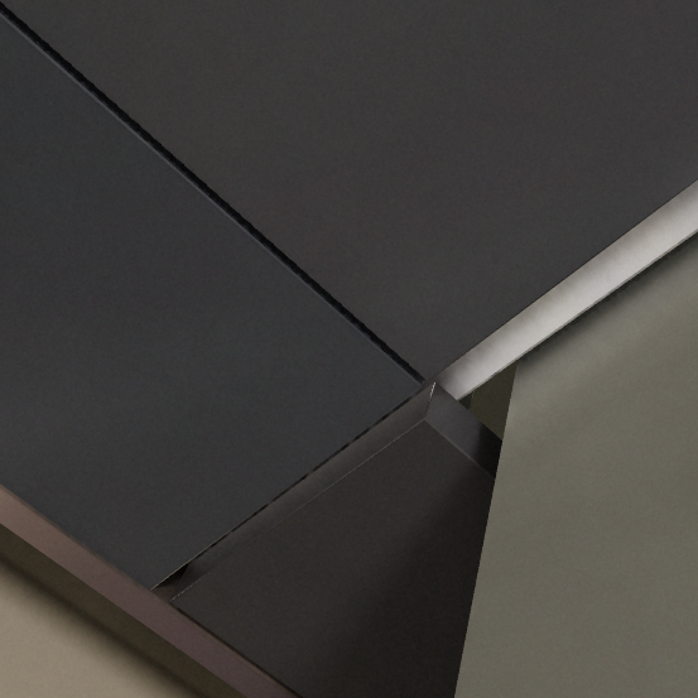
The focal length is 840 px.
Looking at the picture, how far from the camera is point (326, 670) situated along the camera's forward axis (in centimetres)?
31.7

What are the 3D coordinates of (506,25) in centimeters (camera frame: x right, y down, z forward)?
(3.2, -6.6, 17.2)

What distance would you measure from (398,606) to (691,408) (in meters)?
0.153

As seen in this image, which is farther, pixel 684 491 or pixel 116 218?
pixel 116 218

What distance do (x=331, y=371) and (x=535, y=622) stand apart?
10.0 cm

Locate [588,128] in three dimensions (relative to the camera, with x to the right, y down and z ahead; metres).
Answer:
(0.051, -0.047, 0.179)

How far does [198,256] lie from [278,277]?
2.2 centimetres

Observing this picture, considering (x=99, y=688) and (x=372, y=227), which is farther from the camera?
(x=99, y=688)

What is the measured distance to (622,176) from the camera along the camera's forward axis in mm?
183

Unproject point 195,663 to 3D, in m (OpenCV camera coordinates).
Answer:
(-0.083, 0.170, 0.454)

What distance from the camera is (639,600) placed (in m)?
0.136

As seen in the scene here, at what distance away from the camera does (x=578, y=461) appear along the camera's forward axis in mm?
181

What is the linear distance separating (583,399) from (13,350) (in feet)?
0.565

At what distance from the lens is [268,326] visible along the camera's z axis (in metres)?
0.231

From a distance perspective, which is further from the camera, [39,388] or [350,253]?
[39,388]

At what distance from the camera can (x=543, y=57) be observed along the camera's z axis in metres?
0.174

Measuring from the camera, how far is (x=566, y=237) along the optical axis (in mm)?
194

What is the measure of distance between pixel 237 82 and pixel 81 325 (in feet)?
0.306

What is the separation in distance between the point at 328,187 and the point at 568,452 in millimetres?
84

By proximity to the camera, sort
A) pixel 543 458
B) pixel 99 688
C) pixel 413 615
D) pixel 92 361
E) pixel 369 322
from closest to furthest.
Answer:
pixel 543 458 → pixel 369 322 → pixel 92 361 → pixel 413 615 → pixel 99 688

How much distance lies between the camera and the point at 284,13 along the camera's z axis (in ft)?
0.602

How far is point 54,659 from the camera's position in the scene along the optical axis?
40.9 centimetres

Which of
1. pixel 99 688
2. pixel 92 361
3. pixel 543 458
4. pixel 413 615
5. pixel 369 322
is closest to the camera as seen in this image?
pixel 543 458
